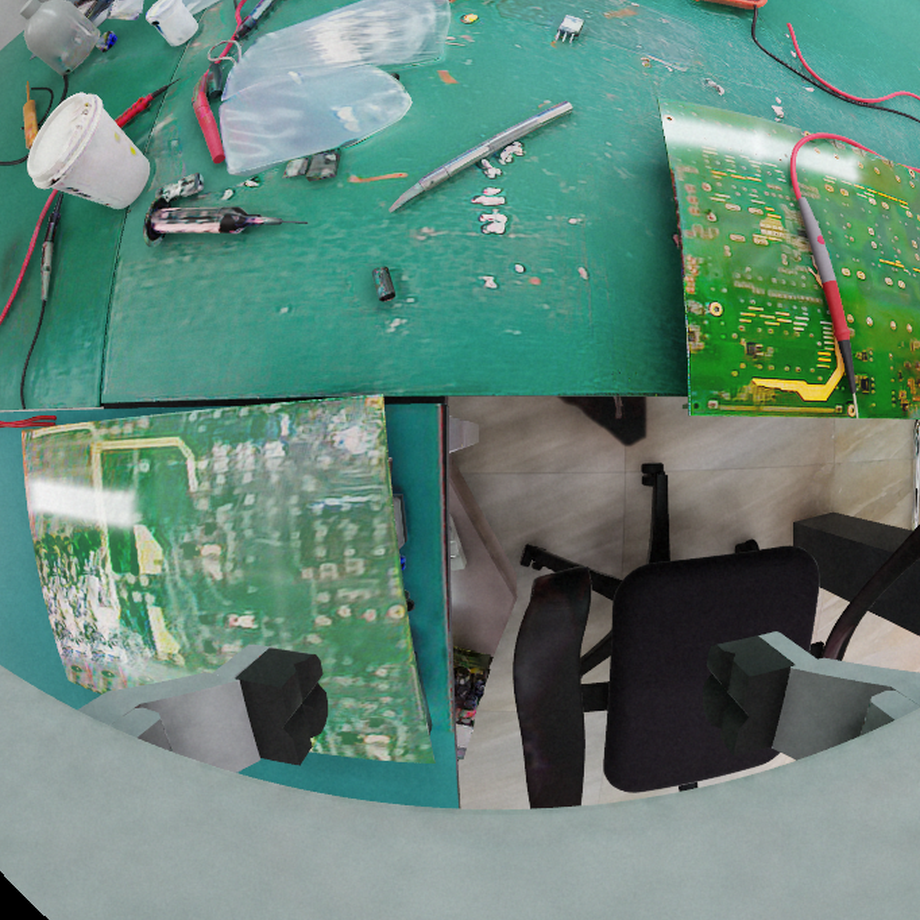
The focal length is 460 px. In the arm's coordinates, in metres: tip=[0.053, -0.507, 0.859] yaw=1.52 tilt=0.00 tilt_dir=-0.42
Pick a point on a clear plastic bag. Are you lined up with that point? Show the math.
Clear plastic bag: pixel (382, 27)
Spot straight below the gripper: (508, 456)
Error right in the picture ≈ -0.088 m
Error up in the picture ≈ 0.359 m
Picture right, in the arm's axes = (cos(yaw), sin(yaw)) = (cos(1.52), sin(1.52)) = (0.051, 0.999)
Picture up, in the arm's axes = (-sin(yaw), cos(yaw)) = (-0.999, 0.051)
Move = error right · picture right + error up · picture up = -0.088 · (0.051, 0.999) + 0.359 · (-0.999, 0.051) = (-0.363, -0.070) m
Target = tip + move = (0.053, -0.507) + (-0.363, -0.070) = (-0.310, -0.577) m
Length of the move = √((-0.363)² + (-0.070)²) = 0.370 m
Lined up (within 0.02 m)? 0.370 ≥ 0.02, so no
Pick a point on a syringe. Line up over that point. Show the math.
Syringe: pixel (155, 216)
Spot straight below the gripper: (508, 456)
Error right in the picture ≈ -0.249 m
Error up in the picture ≈ 0.209 m
Picture right, in the arm's axes = (cos(yaw), sin(yaw)) = (cos(1.52), sin(1.52)) = (0.051, 0.999)
Picture up, in the arm's axes = (-sin(yaw), cos(yaw)) = (-0.999, 0.051)
Move = error right · picture right + error up · picture up = -0.249 · (0.051, 0.999) + 0.209 · (-0.999, 0.051) = (-0.221, -0.238) m
Target = tip + move = (0.053, -0.507) + (-0.221, -0.238) = (-0.168, -0.745) m
Length of the move = √((-0.221)² + (-0.238)²) = 0.325 m
Lined up already (within 0.02 m)? 0.325 ≥ 0.02, so no
